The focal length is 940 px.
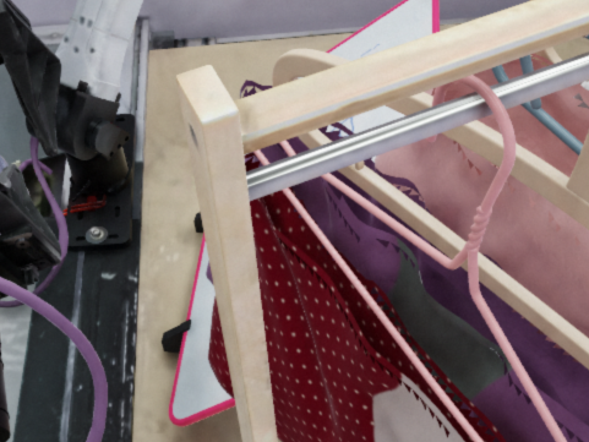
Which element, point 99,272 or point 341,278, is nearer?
point 341,278

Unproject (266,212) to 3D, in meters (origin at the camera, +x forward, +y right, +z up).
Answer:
(0.598, -0.018, 0.005)

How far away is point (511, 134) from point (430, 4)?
625 mm

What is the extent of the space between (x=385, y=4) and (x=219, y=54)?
0.779 feet

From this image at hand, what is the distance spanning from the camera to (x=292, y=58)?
55.3 cm

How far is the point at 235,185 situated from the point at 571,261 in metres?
0.31

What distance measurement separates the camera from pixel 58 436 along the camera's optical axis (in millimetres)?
868

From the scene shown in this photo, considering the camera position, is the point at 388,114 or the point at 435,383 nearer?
the point at 435,383

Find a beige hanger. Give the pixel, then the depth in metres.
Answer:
(583,194), 0.431 metres

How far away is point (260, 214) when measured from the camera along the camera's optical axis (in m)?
0.61

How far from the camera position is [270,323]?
663 millimetres

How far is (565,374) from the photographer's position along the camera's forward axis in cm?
54.2

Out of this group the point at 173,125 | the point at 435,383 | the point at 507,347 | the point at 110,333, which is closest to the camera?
the point at 507,347

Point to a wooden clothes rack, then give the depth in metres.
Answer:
(217,174), 0.292 metres

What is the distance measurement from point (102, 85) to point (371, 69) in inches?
26.75

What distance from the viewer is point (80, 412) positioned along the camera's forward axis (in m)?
0.89

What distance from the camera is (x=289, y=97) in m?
0.30

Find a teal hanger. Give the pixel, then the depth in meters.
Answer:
(547,123), 0.568 meters

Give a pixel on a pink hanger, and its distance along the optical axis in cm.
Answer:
(497, 186), 35.2 cm

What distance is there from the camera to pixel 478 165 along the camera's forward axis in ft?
1.89

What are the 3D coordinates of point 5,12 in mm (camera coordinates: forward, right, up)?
(639, -198, 143)
